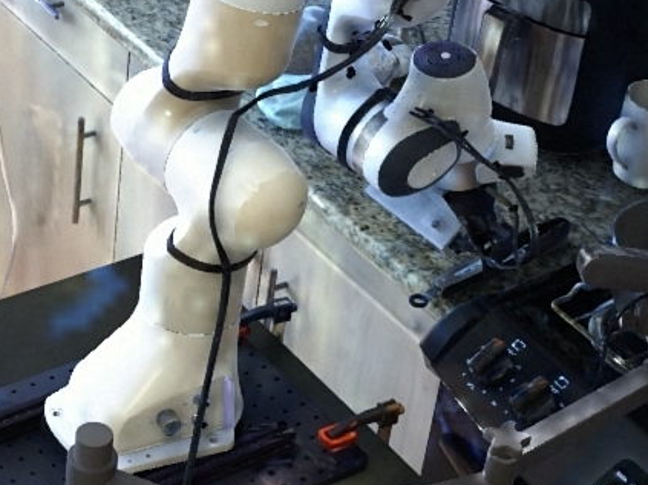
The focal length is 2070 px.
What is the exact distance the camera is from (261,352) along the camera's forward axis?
2.466 meters

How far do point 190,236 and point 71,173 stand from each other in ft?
3.974

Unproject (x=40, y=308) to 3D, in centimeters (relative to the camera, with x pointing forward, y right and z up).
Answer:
(248.0, -34.1, -7.9)

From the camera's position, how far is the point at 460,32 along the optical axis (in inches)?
110.06

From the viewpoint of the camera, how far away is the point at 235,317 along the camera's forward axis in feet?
7.264

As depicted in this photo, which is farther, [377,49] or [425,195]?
[377,49]

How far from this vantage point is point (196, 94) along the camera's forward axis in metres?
2.065

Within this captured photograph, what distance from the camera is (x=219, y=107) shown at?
2098 millimetres

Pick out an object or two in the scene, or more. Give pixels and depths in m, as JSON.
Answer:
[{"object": "white mug", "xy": [644, 144], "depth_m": 2.719}]

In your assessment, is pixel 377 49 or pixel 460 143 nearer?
pixel 460 143

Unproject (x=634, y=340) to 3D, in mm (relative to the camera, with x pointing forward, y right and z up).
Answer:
(2464, 367, -116)

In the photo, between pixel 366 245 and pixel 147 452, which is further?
pixel 366 245

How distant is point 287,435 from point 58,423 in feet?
0.831

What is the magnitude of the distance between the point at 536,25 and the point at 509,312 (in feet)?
1.395

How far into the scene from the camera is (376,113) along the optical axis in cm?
228.2

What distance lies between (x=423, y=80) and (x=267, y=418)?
425 mm

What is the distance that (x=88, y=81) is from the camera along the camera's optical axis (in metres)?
3.144

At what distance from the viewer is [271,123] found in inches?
109.86
